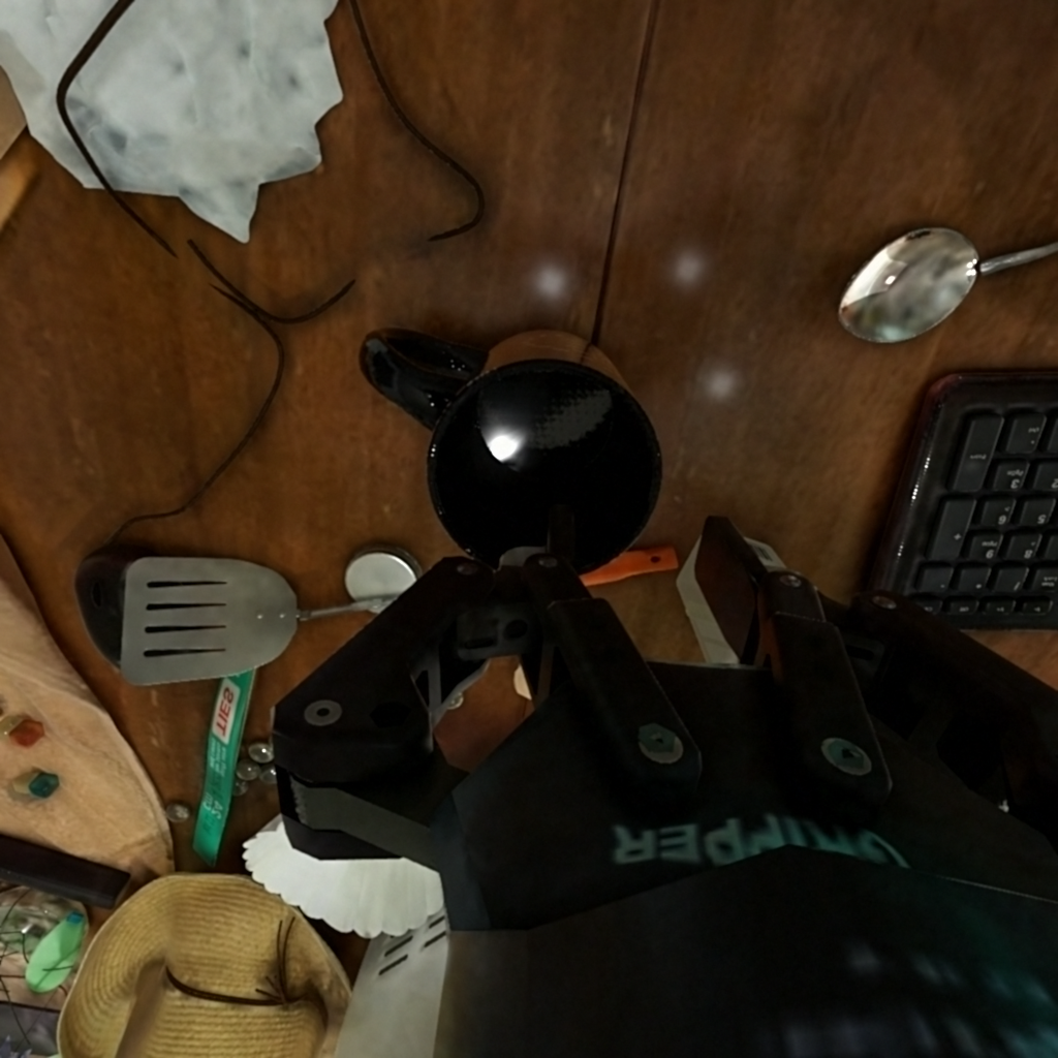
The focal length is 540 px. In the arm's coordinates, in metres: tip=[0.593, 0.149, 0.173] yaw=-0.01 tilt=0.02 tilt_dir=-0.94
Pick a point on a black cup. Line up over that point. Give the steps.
Black cup: at (541, 411)
Going straight down, the gripper lands at: (602, 435)
Offset right in the image ≈ -0.032 m
Offset up in the image ≈ 0.009 m
Image right, in the arm's axes = (cos(yaw), sin(yaw)) = (cos(-0.01), sin(-0.01)) = (1.000, -0.010)
Image up, in the arm's axes = (-sin(yaw), cos(yaw)) = (0.010, 1.000)
Move = offset right × image right + offset up × image up = -0.032 × (1.000, -0.010) + 0.009 × (0.010, 1.000) = (-0.032, 0.009) m
Goal = tip + move = (0.593, 0.149) + (-0.032, 0.009) = (0.561, 0.158) m
Length of the move = √((-0.032)² + 0.009²) = 0.033 m
Lined up before moving (within 0.02 m)? 0.033 ≥ 0.02, so no
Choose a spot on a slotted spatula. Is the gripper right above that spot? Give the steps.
Slotted spatula: at (257, 625)
Going straight down, the gripper lands at: (602, 435)
Offset right in the image ≈ -0.185 m
Offset up in the image ≈ -0.121 m
Image right, in the arm's axes = (cos(yaw), sin(yaw)) = (cos(-0.01), sin(-0.01)) = (1.000, -0.010)
Image up, in the arm's axes = (-sin(yaw), cos(yaw)) = (0.010, 1.000)
Move = offset right × image right + offset up × image up = -0.185 × (1.000, -0.010) + (-0.121) × (0.010, 1.000) = (-0.186, -0.119) m
Goal = tip + move = (0.593, 0.149) + (-0.186, -0.119) = (0.407, 0.030) m
Length of the move = √((-0.186)² + (-0.119)²) = 0.221 m
Lined up (within 0.02 m)? 0.221 ≥ 0.02, so no
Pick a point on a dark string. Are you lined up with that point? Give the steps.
Dark string: at (107, 22)
Going straight down, the gripper lands at: (602, 435)
Offset right in the image ≈ -0.176 m
Offset up in the image ≈ 0.133 m
Image right, in the arm's axes = (cos(yaw), sin(yaw)) = (cos(-0.01), sin(-0.01)) = (1.000, -0.010)
Image up, in the arm's axes = (-sin(yaw), cos(yaw)) = (0.010, 1.000)
Move = offset right × image right + offset up × image up = -0.176 × (1.000, -0.010) + 0.133 × (0.010, 1.000) = (-0.175, 0.135) m
Goal = tip + move = (0.593, 0.149) + (-0.175, 0.135) = (0.418, 0.284) m
Length of the move = √((-0.175)² + 0.135²) = 0.221 m
Lined up (within 0.02 m)? 0.221 ≥ 0.02, so no
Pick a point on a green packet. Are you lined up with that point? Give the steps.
Green packet: at (219, 766)
Going straight down, the gripper lands at: (602, 435)
Offset right in the image ≈ -0.235 m
Offset up in the image ≈ -0.252 m
Image right, in the arm's axes = (cos(yaw), sin(yaw)) = (cos(-0.01), sin(-0.01)) = (1.000, -0.010)
Image up, in the arm's axes = (-sin(yaw), cos(yaw)) = (0.010, 1.000)
Move = offset right × image right + offset up × image up = -0.235 × (1.000, -0.010) + (-0.252) × (0.010, 1.000) = (-0.238, -0.250) m
Goal = tip + move = (0.593, 0.149) + (-0.238, -0.250) = (0.355, -0.101) m
Length of the move = √((-0.238)² + (-0.250)²) = 0.345 m
Lined up (within 0.02 m)? 0.345 ≥ 0.02, so no
